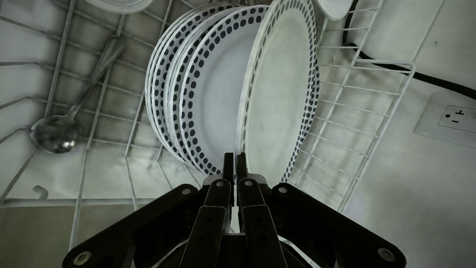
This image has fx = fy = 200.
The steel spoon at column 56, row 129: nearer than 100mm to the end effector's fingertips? No
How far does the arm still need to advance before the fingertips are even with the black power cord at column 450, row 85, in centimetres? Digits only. 12.6
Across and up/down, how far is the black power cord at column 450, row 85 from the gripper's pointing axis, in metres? 0.278 right, then 0.038 up
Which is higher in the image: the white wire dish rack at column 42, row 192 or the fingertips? The fingertips
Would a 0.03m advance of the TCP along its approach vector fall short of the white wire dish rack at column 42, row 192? No
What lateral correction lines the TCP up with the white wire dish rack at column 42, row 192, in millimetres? 179 left
